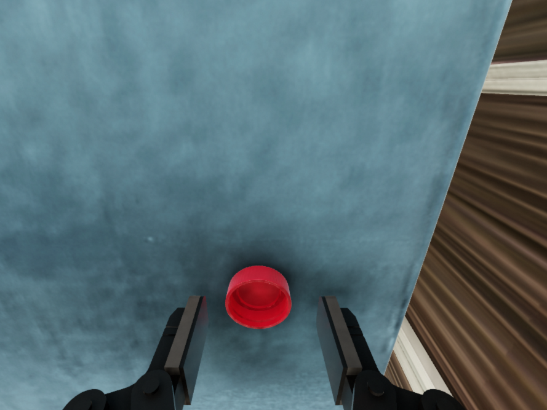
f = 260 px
Operator: At what distance from the camera does point (125, 267) appear? (Unit: cm) Tell me briefly.
Robot: That's 13.3 cm.
Operator: whats closer to the camera the red cap at pixel (259, 286) or point (43, 27)
Tell me briefly.
Robot: Point (43, 27), by the look of it.
Operator: What is the distance between the camera and point (404, 271)? (Unit: cm) Tell me briefly.
Robot: About 13.9 cm from the camera.
Operator: how far away is point (231, 108) from the camera in this shot
(Unit: cm) Tell me briefly.
Robot: Depth: 10.4 cm.
Operator: Would you say point (10, 235) is behind point (462, 32), depth-wise, from the camera's view? Yes or no?
Robot: yes
Operator: dist the red cap at pixel (259, 286) to point (462, 32)? (Unit: cm) Tell me briefly.
Robot: My estimate is 13.2 cm.
